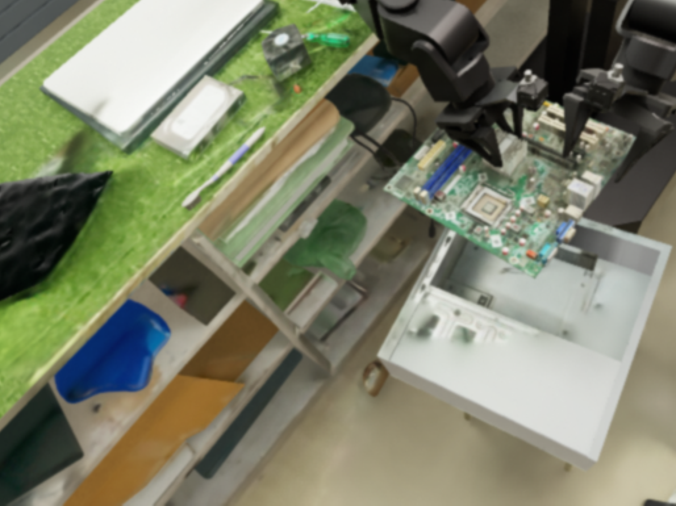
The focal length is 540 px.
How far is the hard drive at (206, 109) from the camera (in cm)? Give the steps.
Actual size ≈ 14.4 cm
Edge pixels: (170, 151), (228, 85)
Size in pixels = √((228 − 170)² + (151 − 85)²) = 88 px
Distance from the camera = focal length × actual size / size in pixels = 540 × 14.4 / 88 = 88.4 cm
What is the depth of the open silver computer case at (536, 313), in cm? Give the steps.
Actual size ≈ 34.7 cm
Edge pixels: (428, 260), (632, 360)
Size in pixels = √((632 − 428)² + (360 − 260)²) = 227 px
Distance from the camera = focal length × actual size / size in pixels = 540 × 34.7 / 227 = 82.5 cm
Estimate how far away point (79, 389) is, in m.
0.920
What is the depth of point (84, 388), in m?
0.921
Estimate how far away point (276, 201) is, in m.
0.942
